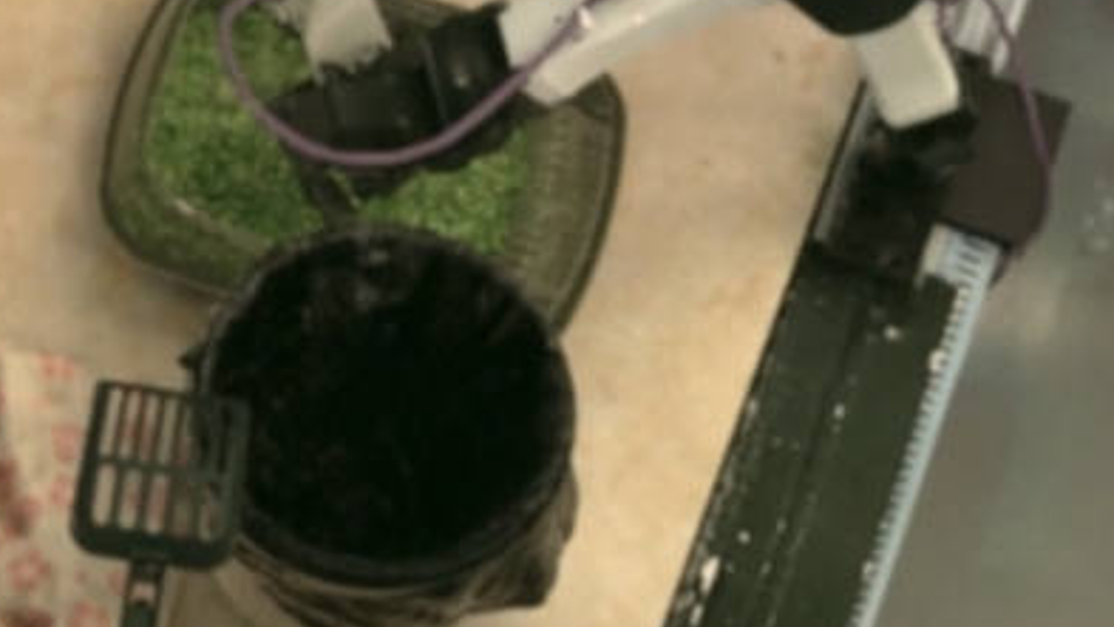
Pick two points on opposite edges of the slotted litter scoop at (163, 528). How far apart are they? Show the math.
Actual span ≈ 9.9 cm
Edge pixels: (71, 514), (237, 541)
Apparent span = √((237 - 71)² + (541 - 514)²) = 168 px
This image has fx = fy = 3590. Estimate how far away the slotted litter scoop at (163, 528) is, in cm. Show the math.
Distance = focal length × actual span / apparent span = 3590 × 9.9 / 168 = 211.6 cm
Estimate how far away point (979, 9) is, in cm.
269.8
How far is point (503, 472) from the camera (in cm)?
232.9
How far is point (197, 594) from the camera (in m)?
2.51
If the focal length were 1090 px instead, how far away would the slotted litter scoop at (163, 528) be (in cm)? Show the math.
Distance = focal length × actual span / apparent span = 1090 × 9.9 / 168 = 64.2 cm
